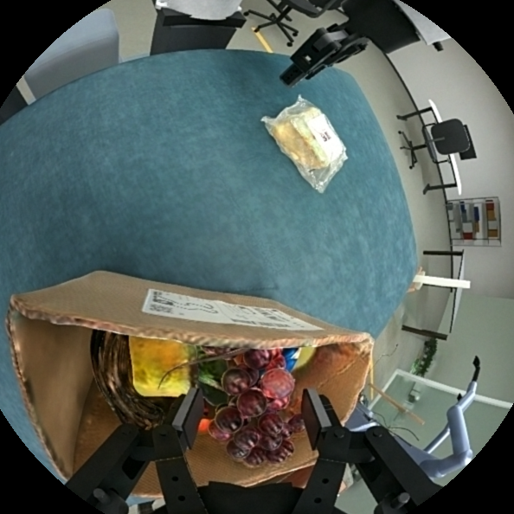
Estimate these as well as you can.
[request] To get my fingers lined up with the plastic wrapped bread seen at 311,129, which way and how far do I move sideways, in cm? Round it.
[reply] 8 centimetres to the right
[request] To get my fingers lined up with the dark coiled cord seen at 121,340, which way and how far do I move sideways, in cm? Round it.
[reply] 14 centimetres to the left
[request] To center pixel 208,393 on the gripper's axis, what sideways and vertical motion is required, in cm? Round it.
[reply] 4 centimetres to the left and 4 centimetres down
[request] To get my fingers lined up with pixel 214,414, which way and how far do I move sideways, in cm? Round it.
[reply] 4 centimetres to the left
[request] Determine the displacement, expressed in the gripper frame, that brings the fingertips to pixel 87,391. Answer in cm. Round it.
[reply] 17 centimetres to the left, 4 centimetres down and 2 centimetres forward
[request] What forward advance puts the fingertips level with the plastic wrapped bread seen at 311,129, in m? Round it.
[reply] 0.14 metres
